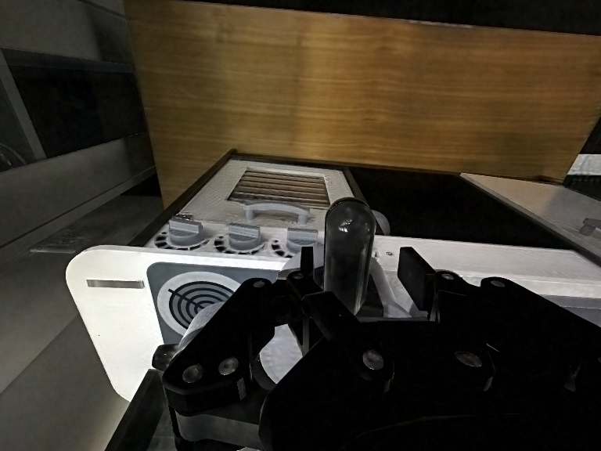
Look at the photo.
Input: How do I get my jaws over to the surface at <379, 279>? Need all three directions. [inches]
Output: right: 1.3, down: 1.5, forward: 1.7
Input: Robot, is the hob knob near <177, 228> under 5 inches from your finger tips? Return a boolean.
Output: false
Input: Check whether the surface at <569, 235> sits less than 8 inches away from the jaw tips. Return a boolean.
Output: false
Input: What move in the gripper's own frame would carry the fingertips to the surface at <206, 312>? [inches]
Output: left: 5.5, down: 4.0, forward: 3.3
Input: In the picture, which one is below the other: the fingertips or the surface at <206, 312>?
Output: the surface at <206, 312>
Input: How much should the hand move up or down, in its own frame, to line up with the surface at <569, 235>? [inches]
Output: down: 2.5
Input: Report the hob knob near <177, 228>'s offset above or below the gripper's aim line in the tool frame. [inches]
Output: down: 1.0
